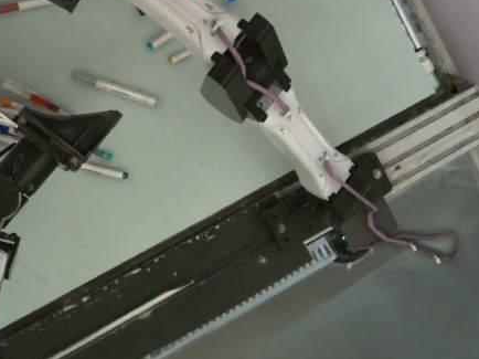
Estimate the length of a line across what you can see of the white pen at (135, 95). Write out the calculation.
Physical size ≈ 9.3 cm
Edge pixels: (96, 82), (158, 103)
Size in pixels = √((158 - 96)² + (103 - 82)²) = 65 px
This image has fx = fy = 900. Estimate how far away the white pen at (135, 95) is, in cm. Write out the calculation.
Depth = focal length × physical size / size in pixels = 900 × 9.3 / 65 = 128.8 cm
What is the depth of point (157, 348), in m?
1.29
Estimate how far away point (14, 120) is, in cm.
110.3
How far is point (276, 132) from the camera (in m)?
1.10
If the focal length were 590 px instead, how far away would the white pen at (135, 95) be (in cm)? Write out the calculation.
Depth = focal length × physical size / size in pixels = 590 × 9.3 / 65 = 84.4 cm
